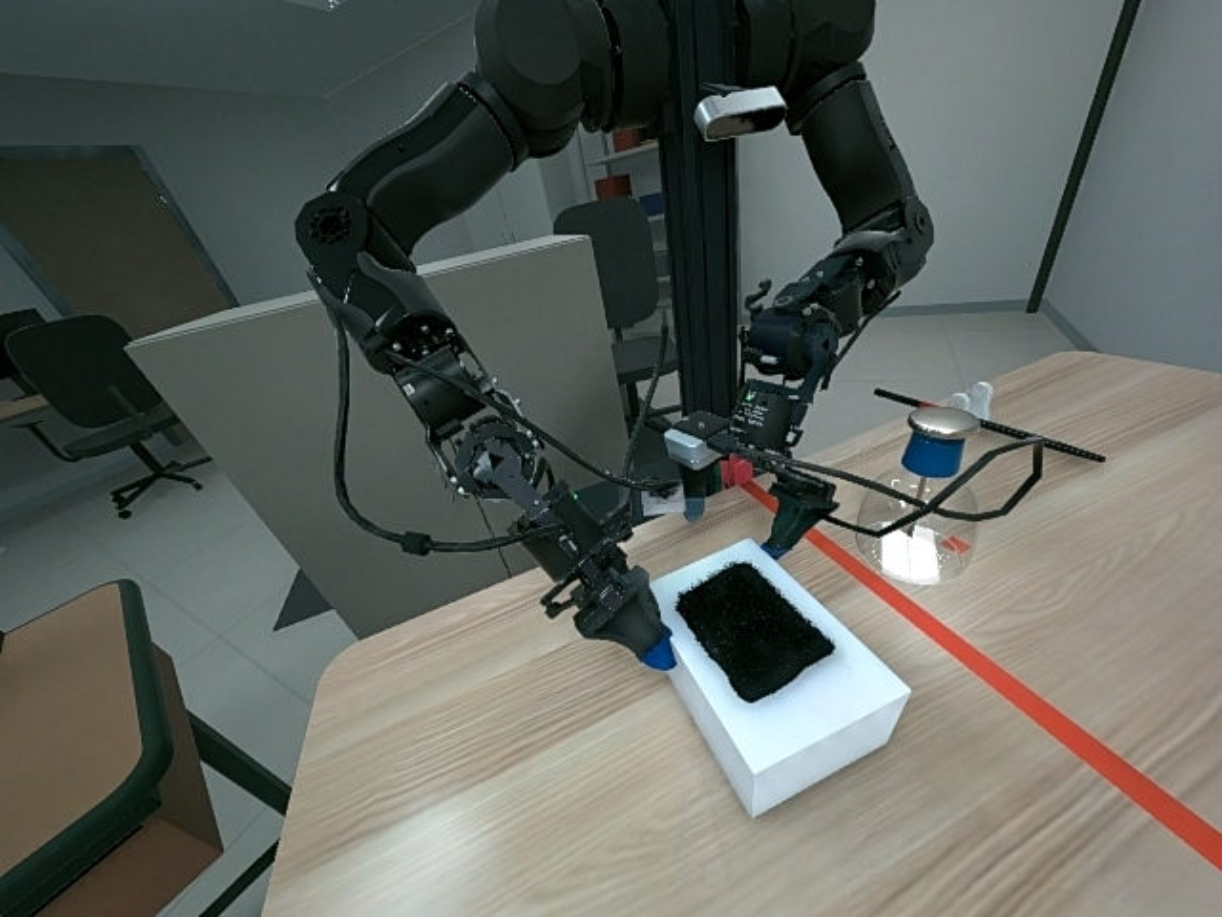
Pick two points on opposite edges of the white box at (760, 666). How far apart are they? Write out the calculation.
Real size ≈ 12.7 cm
Edge pixels: (688, 708), (839, 621)
Apparent size = sqrt((839 - 688)^2 + (708 - 621)^2) = 174 px
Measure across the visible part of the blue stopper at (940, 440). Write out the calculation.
Real size ≈ 5.9 cm
Edge pixels: (935, 477), (945, 407)
Apparent size = sqrt((945 - 935)^2 + (477 - 407)^2) = 71 px
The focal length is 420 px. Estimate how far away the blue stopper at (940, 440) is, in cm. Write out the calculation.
Distance = focal length * real size / apparent size = 420 * 5.9 / 71 = 34.9 cm
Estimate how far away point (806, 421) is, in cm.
204.4
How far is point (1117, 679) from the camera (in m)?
0.303
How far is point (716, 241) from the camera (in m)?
0.469
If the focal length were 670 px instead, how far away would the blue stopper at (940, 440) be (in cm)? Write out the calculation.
Distance = focal length * real size / apparent size = 670 * 5.9 / 71 = 55.7 cm
